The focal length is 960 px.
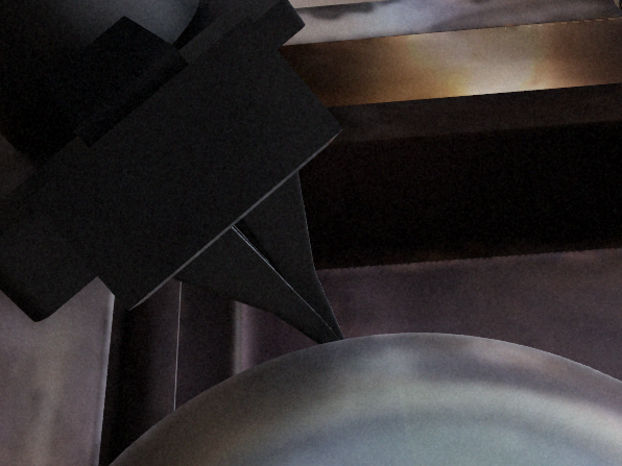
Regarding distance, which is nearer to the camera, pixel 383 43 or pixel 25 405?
pixel 25 405

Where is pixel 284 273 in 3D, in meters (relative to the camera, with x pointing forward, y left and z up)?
(0.243, 0.007, -0.010)

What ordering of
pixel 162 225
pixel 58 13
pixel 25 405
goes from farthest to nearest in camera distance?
1. pixel 25 405
2. pixel 58 13
3. pixel 162 225

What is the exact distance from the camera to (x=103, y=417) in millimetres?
331

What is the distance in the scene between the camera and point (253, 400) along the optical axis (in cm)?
21.9

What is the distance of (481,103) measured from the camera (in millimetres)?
411

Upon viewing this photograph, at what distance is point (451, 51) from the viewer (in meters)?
0.43

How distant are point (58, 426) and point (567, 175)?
0.792 feet

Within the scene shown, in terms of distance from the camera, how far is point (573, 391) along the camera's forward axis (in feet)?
0.72

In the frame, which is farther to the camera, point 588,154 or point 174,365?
point 588,154

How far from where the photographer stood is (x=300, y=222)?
236 mm

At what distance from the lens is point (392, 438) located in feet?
0.68

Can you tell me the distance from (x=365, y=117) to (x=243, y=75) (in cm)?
27.2

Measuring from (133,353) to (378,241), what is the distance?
5.86 inches

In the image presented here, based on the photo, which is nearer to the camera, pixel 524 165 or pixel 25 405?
pixel 25 405

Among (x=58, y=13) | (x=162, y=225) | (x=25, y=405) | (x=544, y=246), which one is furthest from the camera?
(x=544, y=246)

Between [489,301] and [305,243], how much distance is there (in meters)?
0.23

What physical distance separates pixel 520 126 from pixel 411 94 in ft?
0.22

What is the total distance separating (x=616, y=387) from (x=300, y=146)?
120mm

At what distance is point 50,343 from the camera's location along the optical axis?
34.6 centimetres

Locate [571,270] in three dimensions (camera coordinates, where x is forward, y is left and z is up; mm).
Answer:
(454, -123, -18)

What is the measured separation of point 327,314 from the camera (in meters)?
0.26

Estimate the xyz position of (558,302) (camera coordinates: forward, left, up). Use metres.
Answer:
(0.445, -0.115, -0.032)
